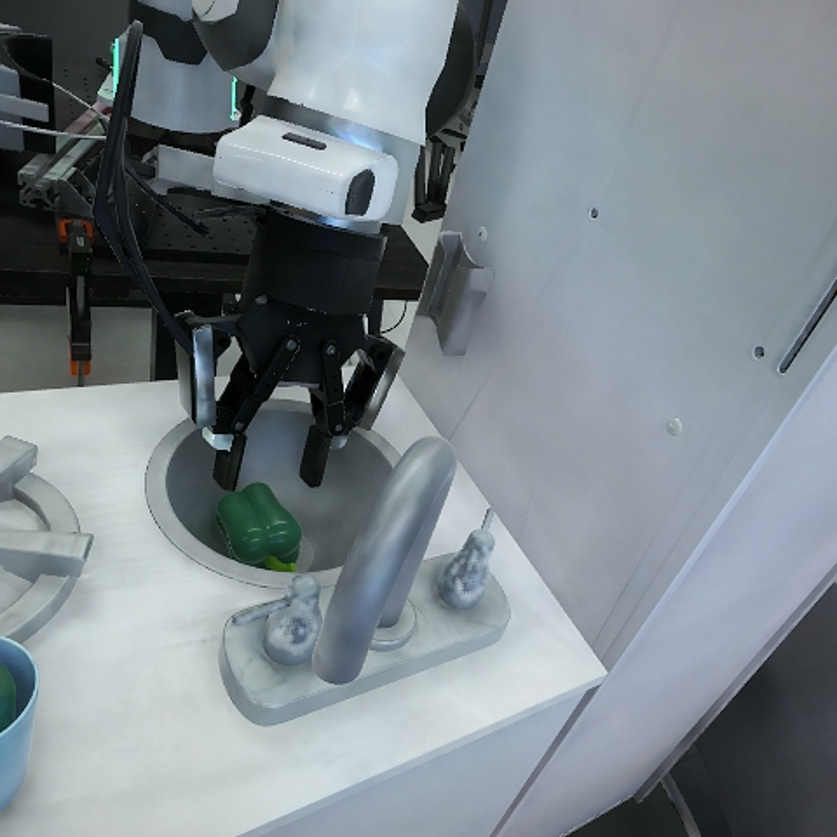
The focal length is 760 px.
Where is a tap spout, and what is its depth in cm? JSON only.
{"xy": [372, 581], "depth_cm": 26.4}
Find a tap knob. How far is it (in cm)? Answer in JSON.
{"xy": [473, 558], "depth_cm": 40.5}
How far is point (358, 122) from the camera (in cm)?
38.9
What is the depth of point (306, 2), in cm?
37.8
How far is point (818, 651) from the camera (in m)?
0.724
